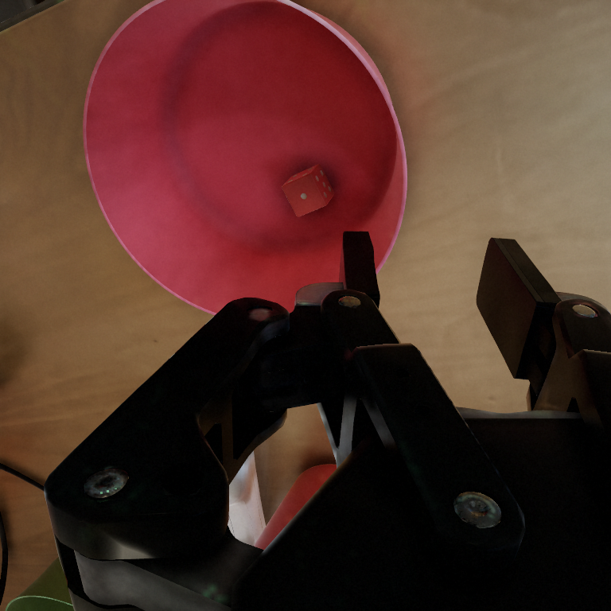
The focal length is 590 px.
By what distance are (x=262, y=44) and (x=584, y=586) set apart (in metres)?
0.210

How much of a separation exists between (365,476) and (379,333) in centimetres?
3.4

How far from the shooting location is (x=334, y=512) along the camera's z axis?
0.078 meters

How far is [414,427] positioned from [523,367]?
0.066 metres

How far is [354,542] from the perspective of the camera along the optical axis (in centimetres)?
7.4

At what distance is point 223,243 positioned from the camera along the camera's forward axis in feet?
0.855

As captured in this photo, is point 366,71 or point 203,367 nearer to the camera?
point 203,367

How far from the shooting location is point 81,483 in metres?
0.077

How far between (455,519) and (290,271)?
18.6 cm

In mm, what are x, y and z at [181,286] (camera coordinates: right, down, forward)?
(-50, -8, 239)

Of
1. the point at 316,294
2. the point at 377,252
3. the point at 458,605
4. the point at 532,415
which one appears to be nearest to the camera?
the point at 458,605

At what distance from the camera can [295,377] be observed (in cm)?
12.0

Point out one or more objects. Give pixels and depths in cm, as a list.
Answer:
- red die (302, 190): 23.3 cm

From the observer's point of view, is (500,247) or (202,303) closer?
(500,247)

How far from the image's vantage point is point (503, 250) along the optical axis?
0.154 metres

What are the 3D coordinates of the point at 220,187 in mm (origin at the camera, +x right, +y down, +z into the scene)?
(-37, -52, 259)

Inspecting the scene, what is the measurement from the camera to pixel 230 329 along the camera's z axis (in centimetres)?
11.0

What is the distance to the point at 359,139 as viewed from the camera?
0.762ft
